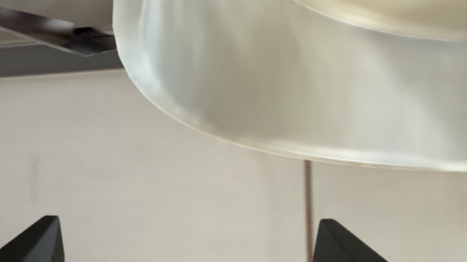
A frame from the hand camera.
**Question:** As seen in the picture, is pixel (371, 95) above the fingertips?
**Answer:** Yes.

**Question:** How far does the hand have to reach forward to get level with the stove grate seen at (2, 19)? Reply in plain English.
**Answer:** The gripper's remaining advance to be level with the stove grate seen at (2, 19) is 20.0 centimeters.

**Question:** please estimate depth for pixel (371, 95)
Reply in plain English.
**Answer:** The camera is separated from pixel (371, 95) by 24.5 centimeters.

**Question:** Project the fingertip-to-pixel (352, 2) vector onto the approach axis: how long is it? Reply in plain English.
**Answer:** The approach depth from the fingertips to pixel (352, 2) is about 12.6 centimeters.

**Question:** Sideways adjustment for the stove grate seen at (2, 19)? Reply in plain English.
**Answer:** Lining my fingers up with the stove grate seen at (2, 19) takes a sideways move of 10.6 centimeters left.

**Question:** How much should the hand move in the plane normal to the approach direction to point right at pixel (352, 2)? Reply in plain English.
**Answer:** Relative to where the gripper currently aims, pixel (352, 2) lies 6.5 centimeters right and 1.2 centimeters up.

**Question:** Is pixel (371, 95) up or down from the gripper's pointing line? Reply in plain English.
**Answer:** To aim directly at pixel (371, 95), the end effector must shift, in its own frame, down.

